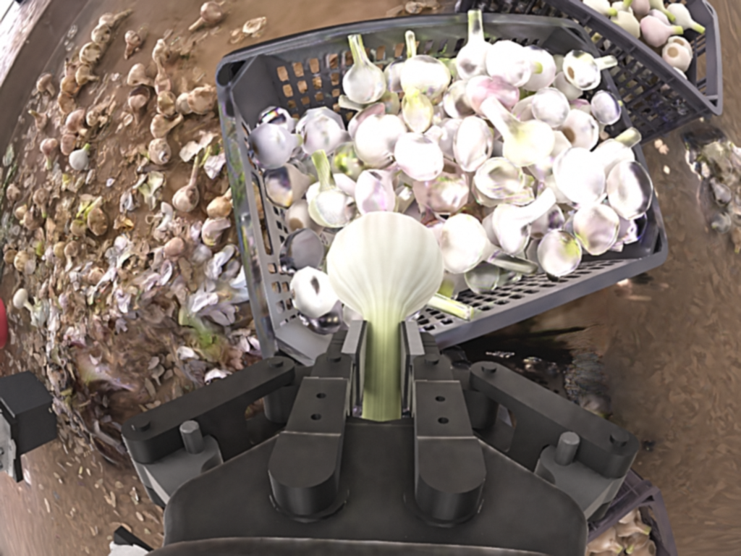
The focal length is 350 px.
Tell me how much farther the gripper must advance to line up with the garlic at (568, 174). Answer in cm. 13.4 cm
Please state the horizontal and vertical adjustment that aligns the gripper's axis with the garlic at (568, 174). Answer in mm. Right: 153 mm / up: 90 mm
